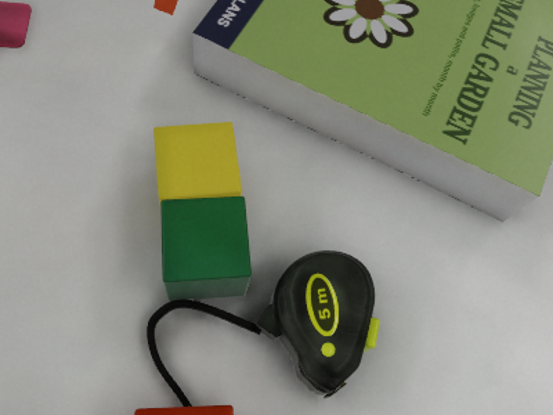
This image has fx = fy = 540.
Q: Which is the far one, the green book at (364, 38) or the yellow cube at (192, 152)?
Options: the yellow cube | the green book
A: the green book
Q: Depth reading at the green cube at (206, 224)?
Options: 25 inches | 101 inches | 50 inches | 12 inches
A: 12 inches
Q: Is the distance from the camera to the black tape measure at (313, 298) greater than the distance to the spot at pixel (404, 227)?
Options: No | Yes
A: No
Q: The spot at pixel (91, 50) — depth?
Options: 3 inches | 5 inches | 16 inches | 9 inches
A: 16 inches
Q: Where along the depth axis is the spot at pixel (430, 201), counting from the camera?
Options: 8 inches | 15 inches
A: 15 inches
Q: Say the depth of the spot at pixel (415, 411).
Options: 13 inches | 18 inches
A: 13 inches
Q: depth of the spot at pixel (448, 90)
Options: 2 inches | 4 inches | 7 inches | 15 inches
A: 15 inches
